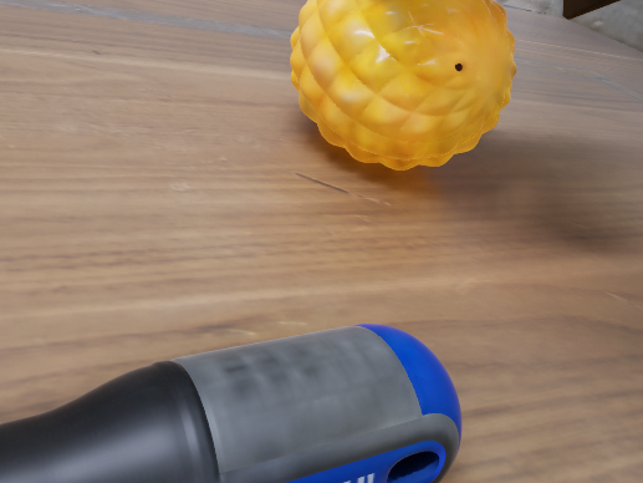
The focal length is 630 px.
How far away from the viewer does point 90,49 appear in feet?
0.968

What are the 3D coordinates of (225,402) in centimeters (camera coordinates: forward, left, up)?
(9.2, 1.4, -2.4)

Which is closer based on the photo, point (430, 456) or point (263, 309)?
point (430, 456)

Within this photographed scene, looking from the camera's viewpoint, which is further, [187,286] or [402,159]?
[402,159]

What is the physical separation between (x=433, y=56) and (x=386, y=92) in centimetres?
1.9

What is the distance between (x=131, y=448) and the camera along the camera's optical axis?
8.4 centimetres

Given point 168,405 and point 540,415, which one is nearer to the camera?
point 168,405

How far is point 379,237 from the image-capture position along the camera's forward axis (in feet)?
0.710

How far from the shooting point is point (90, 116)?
0.234 meters

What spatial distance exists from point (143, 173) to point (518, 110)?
275mm

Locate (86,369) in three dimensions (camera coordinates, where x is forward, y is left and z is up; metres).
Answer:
(0.132, 0.051, -0.027)

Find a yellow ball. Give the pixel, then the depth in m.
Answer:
(409, 34), 0.213 m

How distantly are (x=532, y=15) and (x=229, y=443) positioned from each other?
32.82 inches

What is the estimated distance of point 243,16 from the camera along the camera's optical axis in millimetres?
424

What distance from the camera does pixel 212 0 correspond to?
0.441m

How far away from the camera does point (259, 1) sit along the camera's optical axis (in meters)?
0.476

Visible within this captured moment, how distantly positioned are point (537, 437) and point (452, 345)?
0.032m

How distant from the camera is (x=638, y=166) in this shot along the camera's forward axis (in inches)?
14.50
